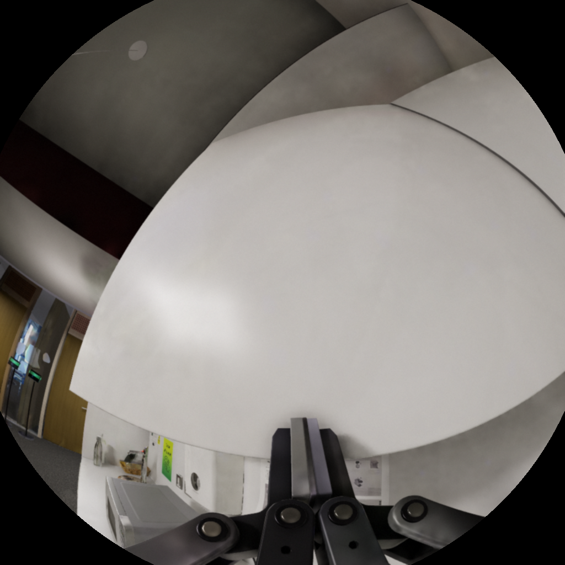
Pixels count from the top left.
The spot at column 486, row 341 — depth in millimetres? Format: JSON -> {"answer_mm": 73}
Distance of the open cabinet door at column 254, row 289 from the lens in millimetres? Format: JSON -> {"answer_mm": 140}
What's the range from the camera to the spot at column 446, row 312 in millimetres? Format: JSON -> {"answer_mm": 92}
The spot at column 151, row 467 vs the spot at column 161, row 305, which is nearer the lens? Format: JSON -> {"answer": "spot at column 161, row 305"}
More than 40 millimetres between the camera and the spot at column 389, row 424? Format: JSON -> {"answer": true}
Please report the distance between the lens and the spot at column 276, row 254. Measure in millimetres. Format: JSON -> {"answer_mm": 155}
